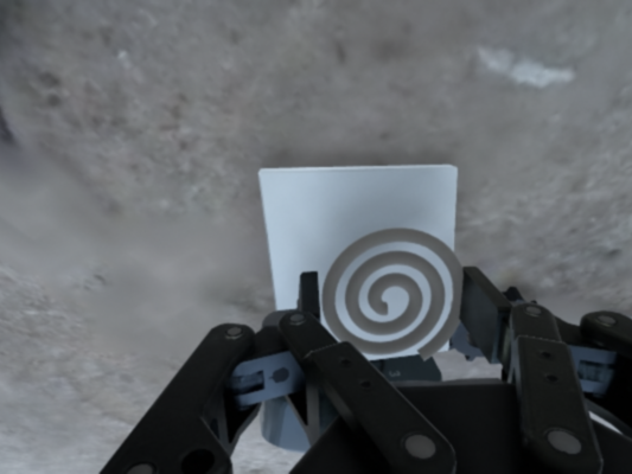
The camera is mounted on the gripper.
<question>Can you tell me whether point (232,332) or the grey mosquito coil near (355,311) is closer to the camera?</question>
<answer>point (232,332)</answer>
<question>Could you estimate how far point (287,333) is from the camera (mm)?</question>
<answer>113 mm</answer>
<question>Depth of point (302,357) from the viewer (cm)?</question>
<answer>10.3 cm</answer>
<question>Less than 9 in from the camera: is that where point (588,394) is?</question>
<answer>yes</answer>
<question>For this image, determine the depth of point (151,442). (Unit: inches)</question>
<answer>3.0 in</answer>
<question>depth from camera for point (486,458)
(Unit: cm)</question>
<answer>7.5 cm</answer>
